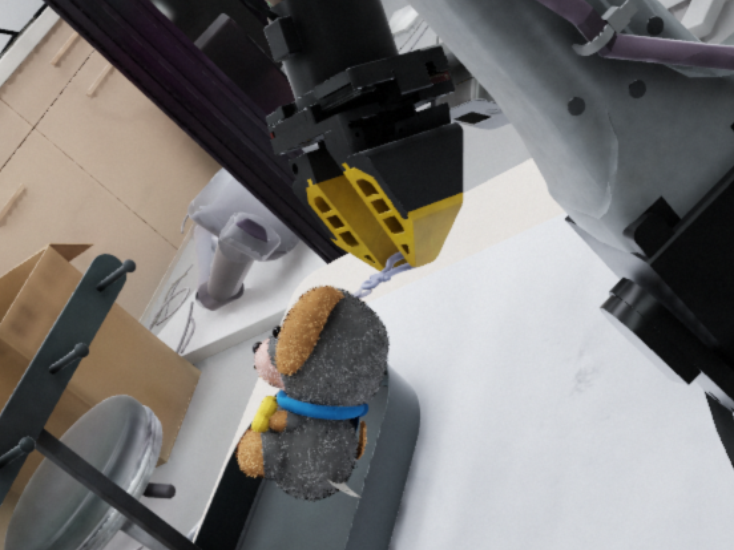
Need depth of the plush dog toy at x=334, y=359 from the camera. Use a full sentence.

The camera is separated from the plush dog toy at x=334, y=359 by 474 millimeters.

depth of the spot at x=368, y=130
Use a full sentence.

Along the camera's viewing axis, the spot at x=368, y=130 is 483 millimeters out.

Compare the depth of the spot at x=665, y=205 and the spot at x=482, y=502. Which is farther? Use a full sentence.

Between the spot at x=482, y=502 and the spot at x=665, y=205, the one that lies farther from the camera is the spot at x=482, y=502.

